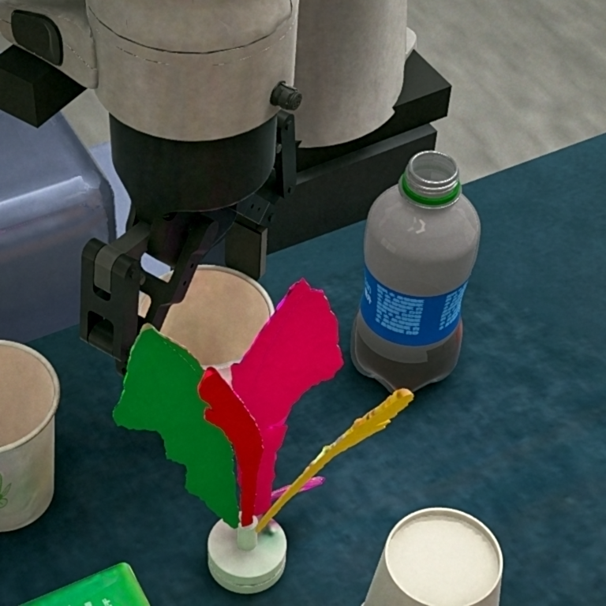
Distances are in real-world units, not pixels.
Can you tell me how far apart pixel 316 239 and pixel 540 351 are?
160 millimetres

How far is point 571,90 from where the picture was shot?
219.2cm

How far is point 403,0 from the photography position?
3.074 feet

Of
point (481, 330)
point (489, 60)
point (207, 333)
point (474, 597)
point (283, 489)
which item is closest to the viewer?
point (474, 597)

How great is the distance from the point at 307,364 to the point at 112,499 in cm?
15.4

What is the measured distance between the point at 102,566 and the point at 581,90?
1633 millimetres

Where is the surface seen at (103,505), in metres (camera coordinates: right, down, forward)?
(-0.106, 0.108, 0.748)

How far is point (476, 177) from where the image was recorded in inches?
80.48

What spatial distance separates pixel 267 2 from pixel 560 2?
189.1cm

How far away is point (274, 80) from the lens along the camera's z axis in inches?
22.93

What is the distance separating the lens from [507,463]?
77.9 centimetres

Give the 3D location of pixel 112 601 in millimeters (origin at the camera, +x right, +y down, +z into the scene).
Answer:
(-87, 137, 643)

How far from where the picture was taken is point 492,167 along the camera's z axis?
2.06 m

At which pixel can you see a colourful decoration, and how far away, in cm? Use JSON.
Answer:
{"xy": [281, 347], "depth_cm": 65.7}

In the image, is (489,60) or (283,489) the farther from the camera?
(489,60)

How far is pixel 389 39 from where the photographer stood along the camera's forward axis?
91.8 cm

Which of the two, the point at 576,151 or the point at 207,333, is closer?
the point at 207,333

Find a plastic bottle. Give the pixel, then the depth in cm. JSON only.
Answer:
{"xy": [416, 271], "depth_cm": 72.4}

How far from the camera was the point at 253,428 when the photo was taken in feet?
2.04
